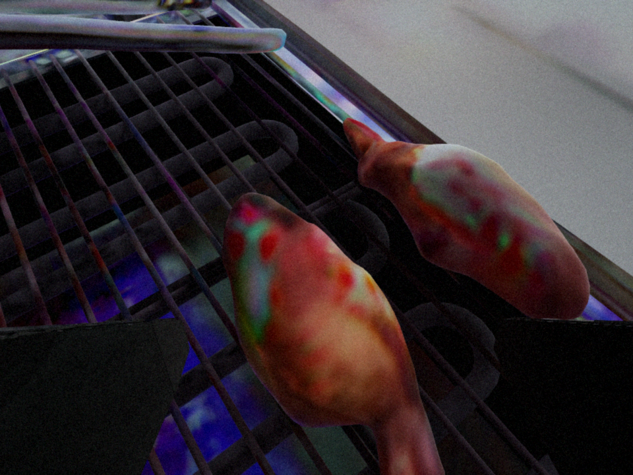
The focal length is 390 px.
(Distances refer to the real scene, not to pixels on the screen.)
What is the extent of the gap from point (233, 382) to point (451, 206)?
24.9cm

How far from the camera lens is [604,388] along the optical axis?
0.069m

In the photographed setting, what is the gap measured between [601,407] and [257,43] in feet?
0.892

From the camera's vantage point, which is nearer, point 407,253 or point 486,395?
point 486,395

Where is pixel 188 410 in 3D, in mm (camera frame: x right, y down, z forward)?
(-104, 141, 322)

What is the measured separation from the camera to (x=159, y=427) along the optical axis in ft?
0.300

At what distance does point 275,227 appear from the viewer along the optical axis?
0.164 meters

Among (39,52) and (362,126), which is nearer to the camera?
(362,126)

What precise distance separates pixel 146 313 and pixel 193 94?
0.180 metres

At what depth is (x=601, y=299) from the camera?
19.0 cm

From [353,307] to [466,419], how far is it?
0.769ft

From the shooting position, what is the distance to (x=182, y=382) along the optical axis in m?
0.183

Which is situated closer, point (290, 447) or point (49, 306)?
point (290, 447)

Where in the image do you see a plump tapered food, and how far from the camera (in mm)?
(290, 269), 150 mm

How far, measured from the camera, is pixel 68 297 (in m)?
0.377

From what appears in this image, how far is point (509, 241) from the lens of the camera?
15.8 centimetres

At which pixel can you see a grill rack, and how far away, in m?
(183, 287), 0.194 m

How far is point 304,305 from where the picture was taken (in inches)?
5.55

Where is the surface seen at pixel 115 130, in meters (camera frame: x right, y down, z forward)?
(-0.139, -0.075, 0.275)
